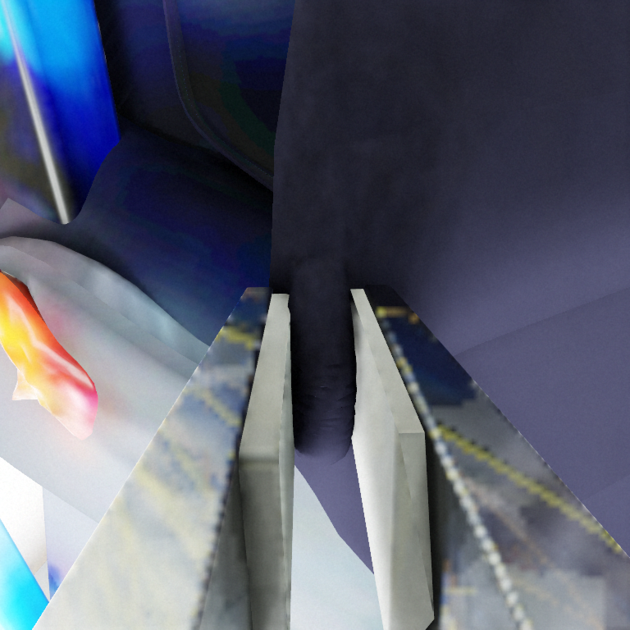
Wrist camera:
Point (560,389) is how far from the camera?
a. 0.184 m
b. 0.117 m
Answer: b
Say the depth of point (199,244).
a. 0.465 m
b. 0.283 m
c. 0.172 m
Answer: b
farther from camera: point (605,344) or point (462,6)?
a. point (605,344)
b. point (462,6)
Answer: a
